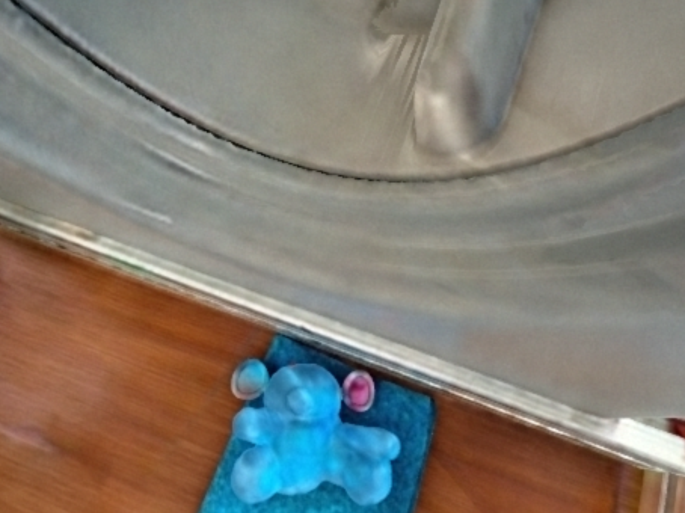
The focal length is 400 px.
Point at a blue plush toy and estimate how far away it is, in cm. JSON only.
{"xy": [329, 450], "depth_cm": 19.1}
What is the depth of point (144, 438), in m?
0.220
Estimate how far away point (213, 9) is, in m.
0.158
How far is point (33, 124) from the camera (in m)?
0.145
